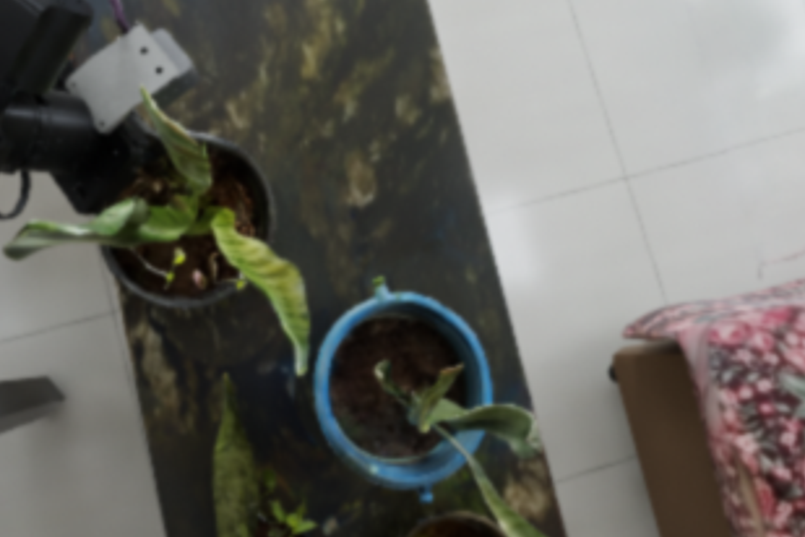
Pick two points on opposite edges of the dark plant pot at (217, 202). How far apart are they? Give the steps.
Physical span: about 14.1 cm
Edges: (156, 304), (223, 138)
Span in pixels = sqrt((223 - 156)^2 + (304 - 138)^2) = 179 px
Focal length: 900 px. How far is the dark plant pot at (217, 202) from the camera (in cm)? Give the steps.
Distance from the camera = focal length * physical span / span in pixels = 900 * 14.1 / 179 = 70.9 cm
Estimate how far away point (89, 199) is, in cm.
62.8
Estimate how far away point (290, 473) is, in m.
0.787
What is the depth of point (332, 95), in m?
0.847
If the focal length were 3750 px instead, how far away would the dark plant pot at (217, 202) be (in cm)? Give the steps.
Distance from the camera = focal length * physical span / span in pixels = 3750 * 14.1 / 179 = 295.4 cm
